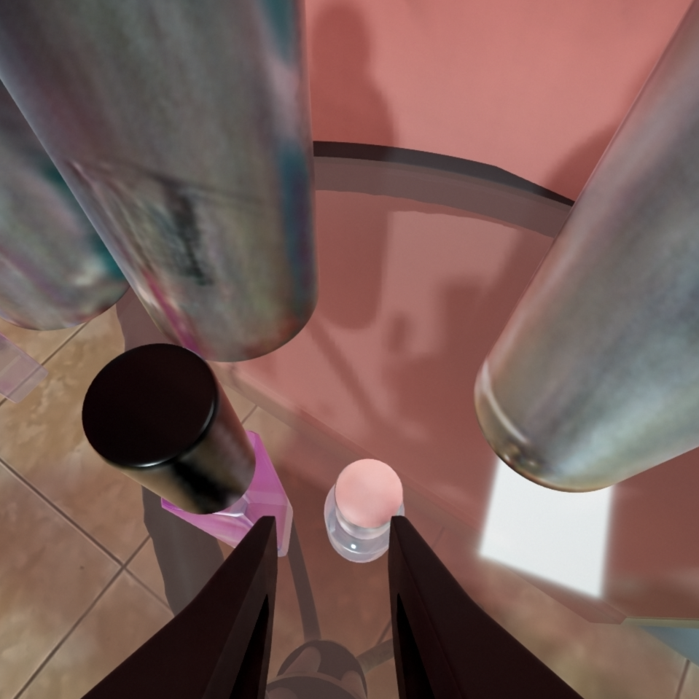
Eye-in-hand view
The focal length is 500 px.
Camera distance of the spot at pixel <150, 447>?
61 mm

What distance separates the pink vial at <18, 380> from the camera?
187 mm

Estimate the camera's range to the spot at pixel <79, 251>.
182 mm

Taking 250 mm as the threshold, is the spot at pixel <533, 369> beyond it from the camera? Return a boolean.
False

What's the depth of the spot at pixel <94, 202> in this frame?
129 mm

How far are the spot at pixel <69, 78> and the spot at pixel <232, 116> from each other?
31 mm

